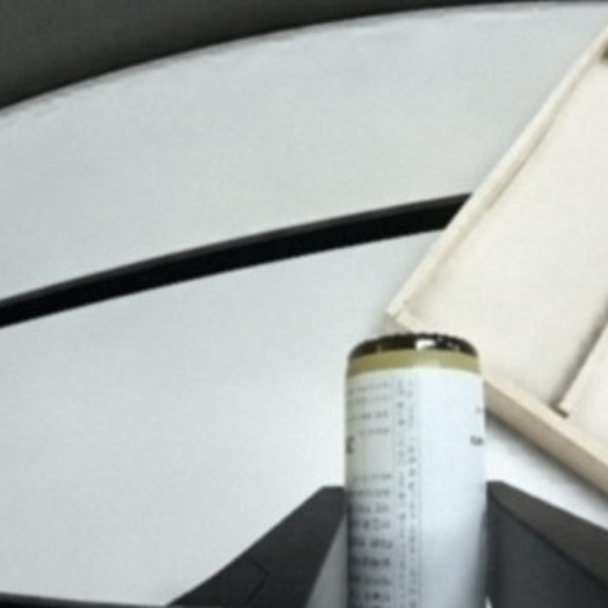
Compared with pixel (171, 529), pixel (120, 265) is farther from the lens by 6 cm.
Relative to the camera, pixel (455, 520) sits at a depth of 9 cm.
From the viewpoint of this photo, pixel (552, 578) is 7 cm away.
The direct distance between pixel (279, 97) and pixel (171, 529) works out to 25 cm.
